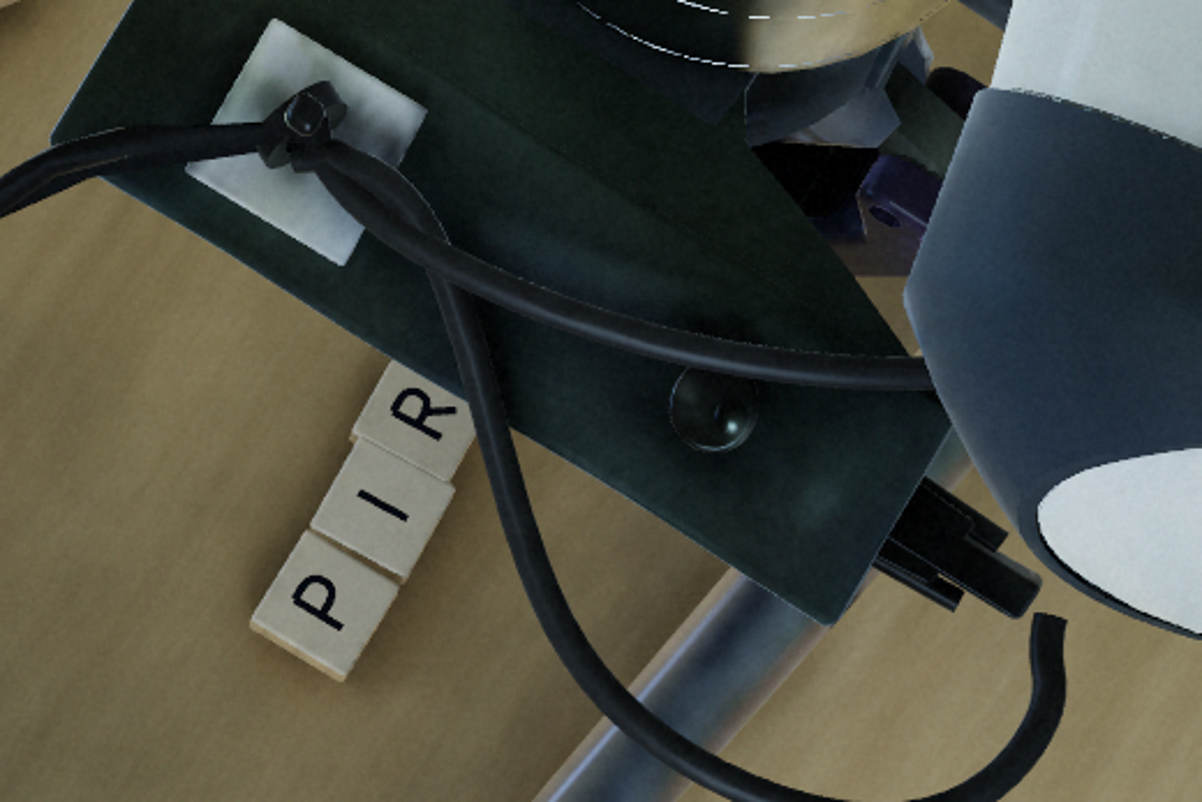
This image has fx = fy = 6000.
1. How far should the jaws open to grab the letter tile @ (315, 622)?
Around 19 mm.
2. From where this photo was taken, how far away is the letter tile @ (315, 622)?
Around 1029 mm.
